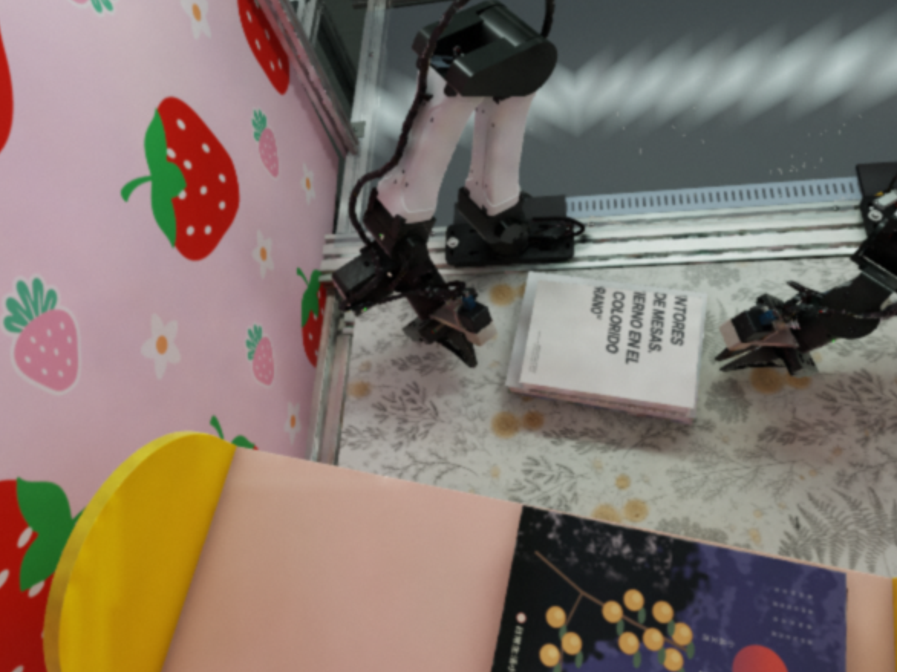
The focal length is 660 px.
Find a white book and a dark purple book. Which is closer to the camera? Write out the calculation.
White book: at (596, 337), depth ~ 88.5 cm
Dark purple book: at (752, 657), depth ~ 40.2 cm
Comparison: 40.2 < 88.5
Closer to the camera: dark purple book
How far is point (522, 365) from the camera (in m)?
0.888
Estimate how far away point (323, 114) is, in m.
1.094
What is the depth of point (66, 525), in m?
0.535
